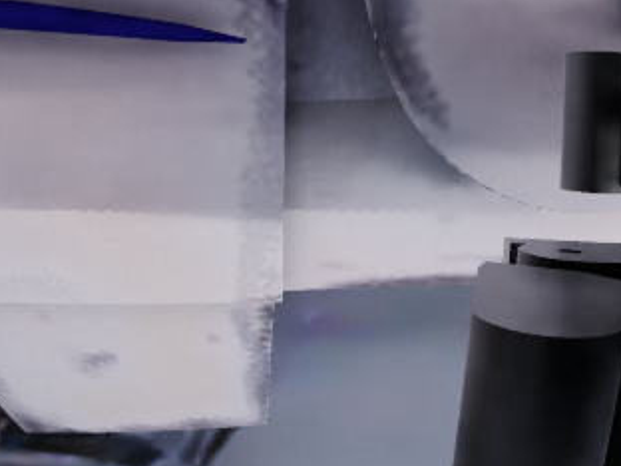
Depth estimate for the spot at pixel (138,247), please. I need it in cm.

Depth: 18.2 cm.

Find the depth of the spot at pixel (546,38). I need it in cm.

The spot at pixel (546,38) sits about 12.3 cm away.

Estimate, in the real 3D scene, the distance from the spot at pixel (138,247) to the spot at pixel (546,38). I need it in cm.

Roughly 12.1 cm.

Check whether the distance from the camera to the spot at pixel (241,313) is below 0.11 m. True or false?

False.

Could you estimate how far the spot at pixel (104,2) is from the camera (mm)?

About 126 mm.

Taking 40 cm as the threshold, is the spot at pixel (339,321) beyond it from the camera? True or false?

True.

